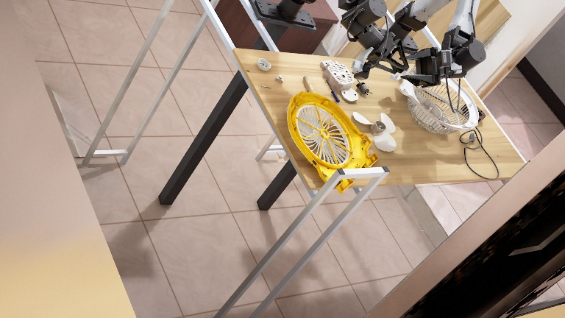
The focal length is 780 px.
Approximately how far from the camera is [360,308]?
3.04m

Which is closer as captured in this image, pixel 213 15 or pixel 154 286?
pixel 213 15

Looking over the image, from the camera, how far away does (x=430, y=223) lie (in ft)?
11.76

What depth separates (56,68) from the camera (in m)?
3.08

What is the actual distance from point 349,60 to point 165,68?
4.216 feet

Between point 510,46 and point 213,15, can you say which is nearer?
point 213,15

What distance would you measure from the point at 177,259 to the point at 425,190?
141.6cm

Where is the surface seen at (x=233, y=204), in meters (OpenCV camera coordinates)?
(-0.193, 0.179, 3.073)

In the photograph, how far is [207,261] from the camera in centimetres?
280.7

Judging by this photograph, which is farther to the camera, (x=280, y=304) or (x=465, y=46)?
(x=280, y=304)

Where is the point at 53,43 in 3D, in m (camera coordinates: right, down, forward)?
(-0.934, -0.472, 3.167)

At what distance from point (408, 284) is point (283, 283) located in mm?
474

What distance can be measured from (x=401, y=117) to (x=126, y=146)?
117.4 centimetres

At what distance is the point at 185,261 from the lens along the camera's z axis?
9.037 ft

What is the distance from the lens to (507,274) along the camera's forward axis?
9.507 ft

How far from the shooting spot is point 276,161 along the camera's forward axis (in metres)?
3.39

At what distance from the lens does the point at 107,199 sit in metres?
2.76
